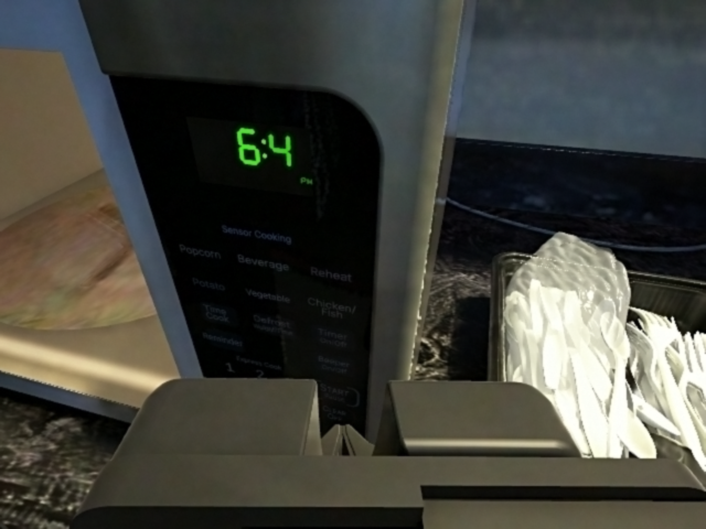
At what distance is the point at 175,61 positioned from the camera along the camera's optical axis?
0.361 ft

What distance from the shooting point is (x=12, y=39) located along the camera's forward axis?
15.6cm

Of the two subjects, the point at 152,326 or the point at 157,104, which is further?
the point at 152,326

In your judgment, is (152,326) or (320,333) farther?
(152,326)

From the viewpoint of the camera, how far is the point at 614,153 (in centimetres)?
59.8

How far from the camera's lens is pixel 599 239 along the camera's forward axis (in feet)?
1.98

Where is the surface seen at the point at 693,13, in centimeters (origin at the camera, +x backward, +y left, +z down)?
(-50.2, -42.1, -31.1)

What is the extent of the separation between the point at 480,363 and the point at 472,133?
38.9cm

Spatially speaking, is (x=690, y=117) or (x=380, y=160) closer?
(x=380, y=160)

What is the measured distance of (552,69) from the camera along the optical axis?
1.866 ft

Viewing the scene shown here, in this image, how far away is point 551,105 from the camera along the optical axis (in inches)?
23.39

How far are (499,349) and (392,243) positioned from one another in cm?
23.9

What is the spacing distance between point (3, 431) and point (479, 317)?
0.46 metres

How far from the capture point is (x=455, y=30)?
0.09 m

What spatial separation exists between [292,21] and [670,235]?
71.8cm

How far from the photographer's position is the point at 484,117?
0.62 metres

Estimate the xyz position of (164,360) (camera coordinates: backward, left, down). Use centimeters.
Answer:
(-34.6, 16.0, 8.2)
